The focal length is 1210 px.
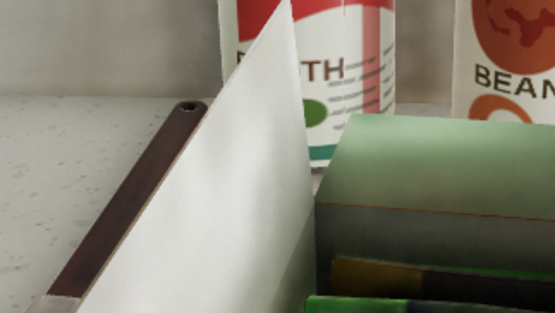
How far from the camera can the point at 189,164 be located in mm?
161

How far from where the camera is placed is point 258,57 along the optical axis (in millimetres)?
193

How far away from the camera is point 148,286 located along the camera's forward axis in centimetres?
14.6

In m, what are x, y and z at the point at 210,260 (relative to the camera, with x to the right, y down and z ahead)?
(-0.009, 0.015, 0.169)

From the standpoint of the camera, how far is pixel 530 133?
0.21 metres

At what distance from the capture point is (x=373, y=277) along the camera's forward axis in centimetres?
22.2

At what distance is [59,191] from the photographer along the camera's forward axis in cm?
47.1

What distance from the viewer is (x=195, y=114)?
0.51 m

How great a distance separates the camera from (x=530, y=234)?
0.22 metres

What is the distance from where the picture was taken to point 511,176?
0.22 metres

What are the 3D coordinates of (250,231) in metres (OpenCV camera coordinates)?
(-0.004, 0.012, 0.189)
